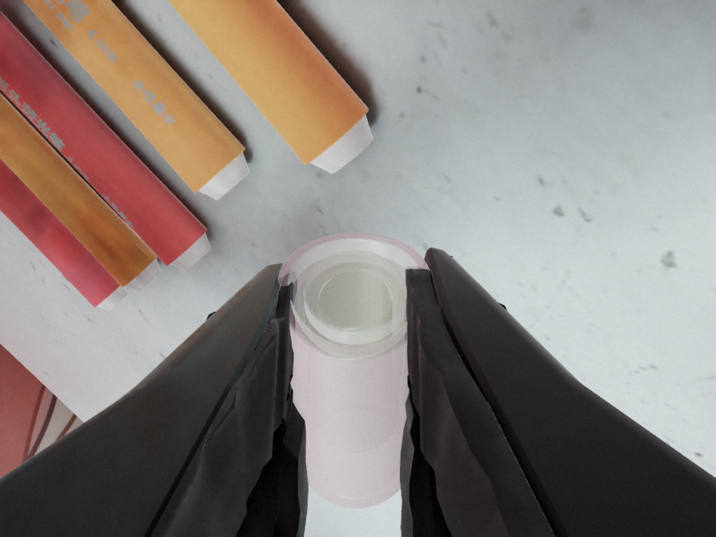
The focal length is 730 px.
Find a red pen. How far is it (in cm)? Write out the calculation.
Location: (28, 81)
Edges: (70, 162), (108, 126)
Size in the image = sqrt((108 - 70)**2 + (162 - 126)**2) = 52 px
Physical size ~ 1.5 cm
Distance from the camera = focal length * physical size / size in the image = 730 * 1.5 / 52 = 21.1 cm
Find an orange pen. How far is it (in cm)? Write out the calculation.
Location: (127, 58)
Edges: (116, 104), (164, 60)
Size in the image = sqrt((164 - 116)**2 + (104 - 60)**2) = 65 px
Physical size ~ 1.5 cm
Distance from the camera = focal length * physical size / size in the image = 730 * 1.5 / 65 = 16.8 cm
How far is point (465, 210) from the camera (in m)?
0.147
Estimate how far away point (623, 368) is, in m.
0.151
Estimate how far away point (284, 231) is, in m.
0.196
